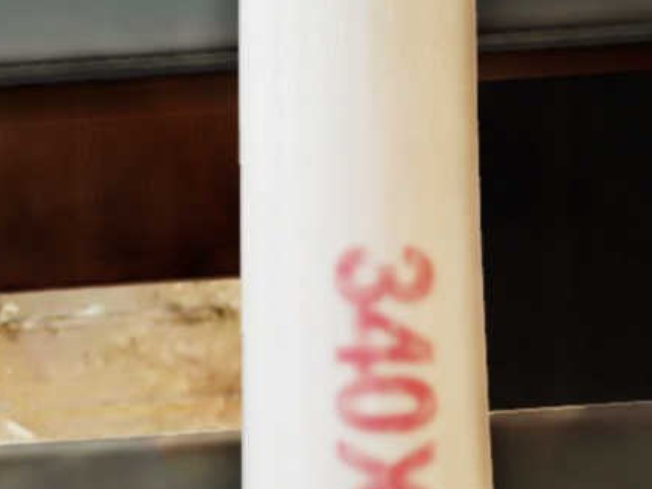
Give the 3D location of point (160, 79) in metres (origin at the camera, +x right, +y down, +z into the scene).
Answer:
(-0.055, -0.055, 0.423)

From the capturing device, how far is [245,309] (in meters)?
0.160

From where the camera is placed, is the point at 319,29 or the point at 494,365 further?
the point at 494,365

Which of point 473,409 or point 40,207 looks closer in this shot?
point 473,409

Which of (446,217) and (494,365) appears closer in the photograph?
(446,217)

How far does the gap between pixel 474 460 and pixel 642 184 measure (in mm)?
264

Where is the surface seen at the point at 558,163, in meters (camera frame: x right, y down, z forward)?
(0.075, -0.026, 0.403)

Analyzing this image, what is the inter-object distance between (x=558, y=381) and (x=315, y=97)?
10.01 inches

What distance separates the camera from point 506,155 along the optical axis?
40.5 cm

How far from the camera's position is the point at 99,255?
1.366 ft

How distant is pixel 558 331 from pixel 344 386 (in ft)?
0.832

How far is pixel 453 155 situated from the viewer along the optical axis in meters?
0.159

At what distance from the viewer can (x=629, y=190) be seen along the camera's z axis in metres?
0.400

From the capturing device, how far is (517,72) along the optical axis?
1.356ft

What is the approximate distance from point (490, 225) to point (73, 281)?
0.137 m

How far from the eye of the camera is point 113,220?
418mm

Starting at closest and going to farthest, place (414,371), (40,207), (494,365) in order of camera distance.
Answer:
(414,371) → (494,365) → (40,207)

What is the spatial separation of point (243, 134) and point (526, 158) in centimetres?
25.2

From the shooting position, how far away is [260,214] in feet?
0.522

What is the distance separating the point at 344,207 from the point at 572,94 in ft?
0.873

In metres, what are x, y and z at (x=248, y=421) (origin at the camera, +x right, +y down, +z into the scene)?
(-0.010, 0.022, 0.158)

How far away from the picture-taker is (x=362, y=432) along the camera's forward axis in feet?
0.495

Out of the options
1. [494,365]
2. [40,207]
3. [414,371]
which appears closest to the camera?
[414,371]
